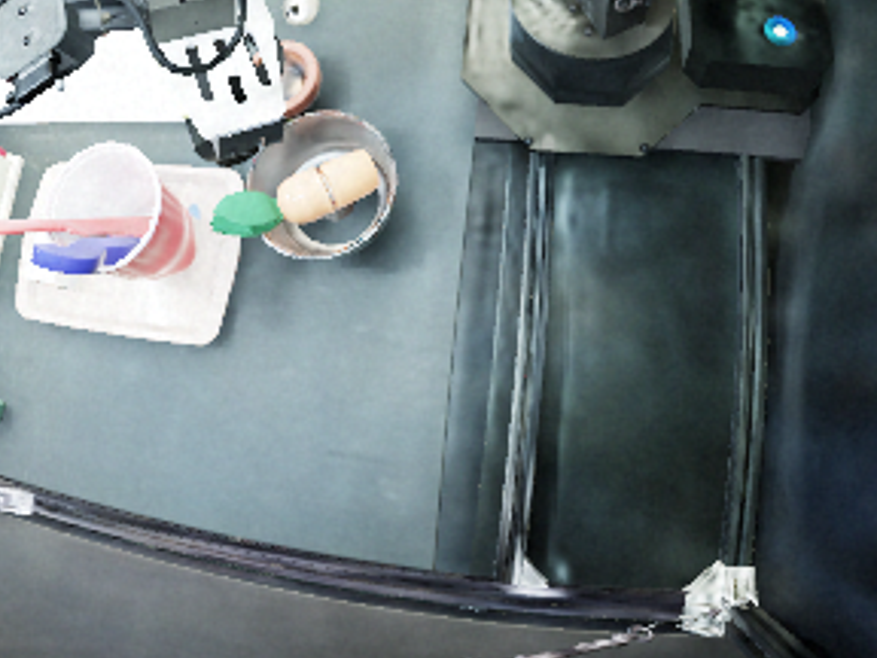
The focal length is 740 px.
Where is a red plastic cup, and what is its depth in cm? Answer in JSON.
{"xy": [162, 251], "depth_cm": 53.8}
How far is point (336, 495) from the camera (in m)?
0.533
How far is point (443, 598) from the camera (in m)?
0.478
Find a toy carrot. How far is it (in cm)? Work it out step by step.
Position in the image: (254, 208)
Endpoints: (213, 226), (325, 190)
Apparent size = √((325 - 213)² + (226 - 190)²) = 118 px
Physical size ≈ 8.8 cm
Distance = focal length · physical size / apparent size = 740 · 8.8 / 118 = 55.2 cm
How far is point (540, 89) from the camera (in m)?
0.561
